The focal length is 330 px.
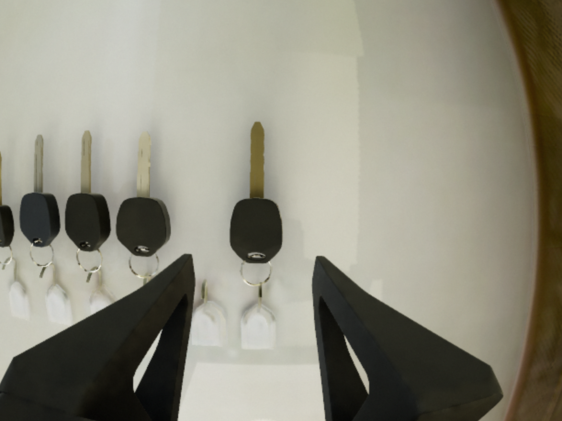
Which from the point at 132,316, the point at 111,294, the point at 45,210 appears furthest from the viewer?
the point at 111,294

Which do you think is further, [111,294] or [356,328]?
[111,294]

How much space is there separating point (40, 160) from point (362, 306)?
214 millimetres

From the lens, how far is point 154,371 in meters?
0.087

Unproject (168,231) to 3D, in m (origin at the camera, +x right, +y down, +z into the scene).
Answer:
(-0.067, 0.013, 0.187)

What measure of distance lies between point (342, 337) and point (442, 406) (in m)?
0.061

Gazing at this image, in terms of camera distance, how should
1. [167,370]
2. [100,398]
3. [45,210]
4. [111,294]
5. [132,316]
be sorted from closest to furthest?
[100,398], [132,316], [167,370], [45,210], [111,294]

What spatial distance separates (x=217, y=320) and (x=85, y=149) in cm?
13.9

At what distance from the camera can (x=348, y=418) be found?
3.28 inches

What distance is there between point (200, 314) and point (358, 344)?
0.493 ft

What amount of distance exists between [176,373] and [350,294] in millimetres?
58

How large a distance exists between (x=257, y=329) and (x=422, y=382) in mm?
167

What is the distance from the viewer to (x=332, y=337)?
0.327 feet

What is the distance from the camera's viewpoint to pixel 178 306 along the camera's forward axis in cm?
10.2

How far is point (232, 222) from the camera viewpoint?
182mm

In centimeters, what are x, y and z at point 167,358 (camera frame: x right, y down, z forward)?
(-3.5, 4.7, 9.1)

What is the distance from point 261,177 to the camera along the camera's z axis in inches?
7.23

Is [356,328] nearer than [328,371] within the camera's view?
Yes

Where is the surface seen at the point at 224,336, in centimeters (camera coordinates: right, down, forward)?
(-3.7, 8.3, 20.1)

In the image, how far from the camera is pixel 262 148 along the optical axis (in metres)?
0.183

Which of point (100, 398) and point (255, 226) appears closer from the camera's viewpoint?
point (100, 398)

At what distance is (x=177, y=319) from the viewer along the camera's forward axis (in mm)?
99

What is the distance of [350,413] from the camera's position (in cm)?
8.4
